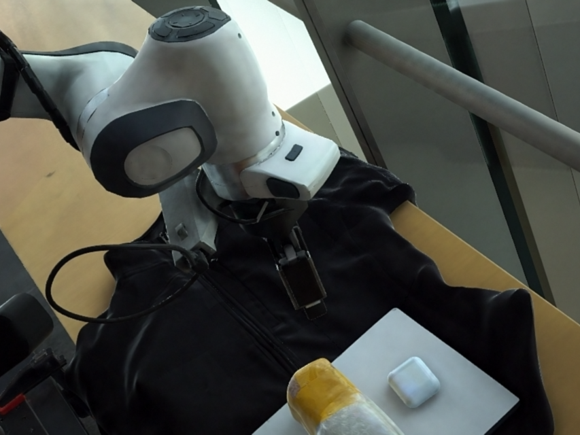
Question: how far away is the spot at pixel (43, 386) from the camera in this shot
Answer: 132.8 centimetres

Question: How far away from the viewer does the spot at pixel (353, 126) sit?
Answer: 146.8 centimetres

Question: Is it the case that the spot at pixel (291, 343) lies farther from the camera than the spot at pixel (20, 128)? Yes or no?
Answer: no

